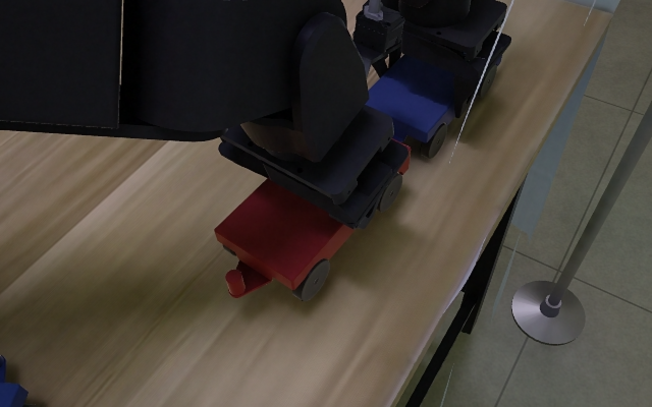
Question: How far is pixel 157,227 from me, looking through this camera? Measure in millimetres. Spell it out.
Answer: Four hundred ninety-eight millimetres.

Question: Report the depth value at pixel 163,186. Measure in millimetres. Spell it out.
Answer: Five hundred twenty-six millimetres.

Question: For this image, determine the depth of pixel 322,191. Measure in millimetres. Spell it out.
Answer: Three hundred forty-nine millimetres.

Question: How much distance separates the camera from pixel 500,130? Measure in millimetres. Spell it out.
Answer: Five hundred fifty-one millimetres.

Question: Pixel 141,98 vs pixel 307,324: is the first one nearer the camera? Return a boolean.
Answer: True

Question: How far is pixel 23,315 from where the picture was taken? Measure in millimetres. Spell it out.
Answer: Four hundred fifty millimetres.

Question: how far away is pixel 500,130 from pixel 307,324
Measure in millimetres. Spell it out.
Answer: Two hundred sixty-six millimetres.

